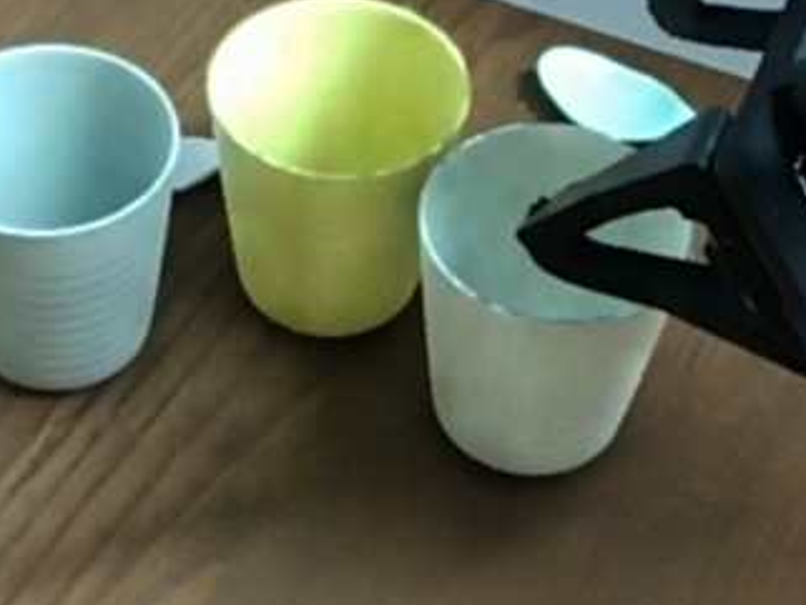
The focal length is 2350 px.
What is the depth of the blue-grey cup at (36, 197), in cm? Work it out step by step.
Real size ~ 10.1 cm
Endpoints: (12, 381), (57, 45)
Apparent size = sqrt((57 - 12)**2 + (381 - 45)**2) = 339 px
Distance = focal length * real size / apparent size = 2350 * 10.1 / 339 = 70.0 cm
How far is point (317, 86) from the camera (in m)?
0.73
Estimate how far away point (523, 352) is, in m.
0.64
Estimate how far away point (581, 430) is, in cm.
67.3
